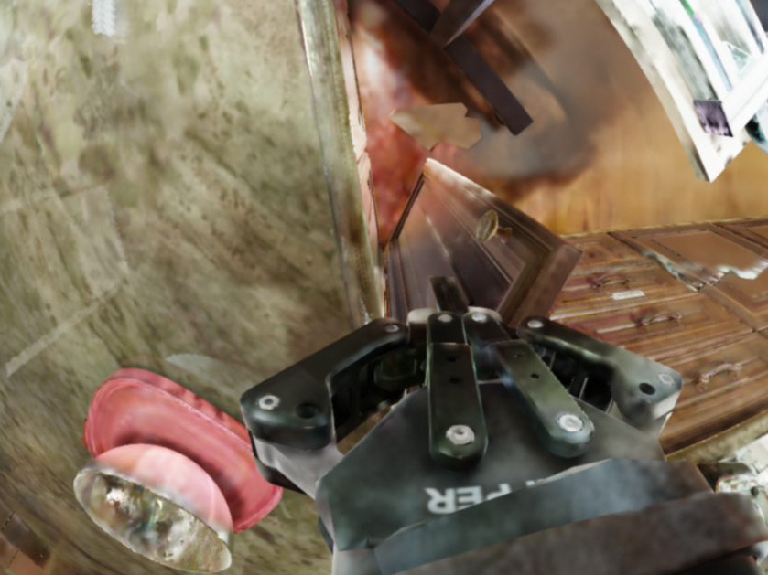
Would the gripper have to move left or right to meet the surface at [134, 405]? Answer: Pretty sure it's left.
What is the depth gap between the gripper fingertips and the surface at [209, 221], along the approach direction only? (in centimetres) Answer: 2.4 centimetres along the approach axis.
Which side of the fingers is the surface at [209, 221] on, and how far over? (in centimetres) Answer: From here, 11.2 centimetres to the left.
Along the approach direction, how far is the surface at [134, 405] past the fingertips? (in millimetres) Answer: Something like 16 millimetres.
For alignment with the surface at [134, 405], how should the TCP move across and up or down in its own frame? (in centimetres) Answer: Go 19.1 centimetres to the left and 9.3 centimetres down.
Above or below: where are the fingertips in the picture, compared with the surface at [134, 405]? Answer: In the picture, the fingertips are above the surface at [134, 405].
